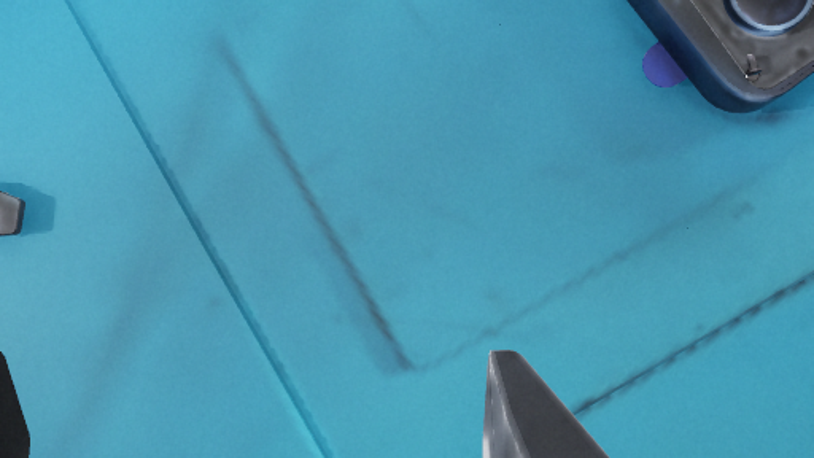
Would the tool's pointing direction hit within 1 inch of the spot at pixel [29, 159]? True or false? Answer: false
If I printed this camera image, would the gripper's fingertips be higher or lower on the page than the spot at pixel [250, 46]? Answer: lower
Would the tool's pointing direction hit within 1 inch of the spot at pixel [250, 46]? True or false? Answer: true
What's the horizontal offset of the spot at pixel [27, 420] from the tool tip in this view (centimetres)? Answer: 4.9 centimetres left
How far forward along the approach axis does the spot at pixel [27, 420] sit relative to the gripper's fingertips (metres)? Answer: 0.043 metres
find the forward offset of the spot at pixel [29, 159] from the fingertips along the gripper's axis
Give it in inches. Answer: 2.8 inches
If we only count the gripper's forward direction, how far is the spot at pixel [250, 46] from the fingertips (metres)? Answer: 0.083 metres
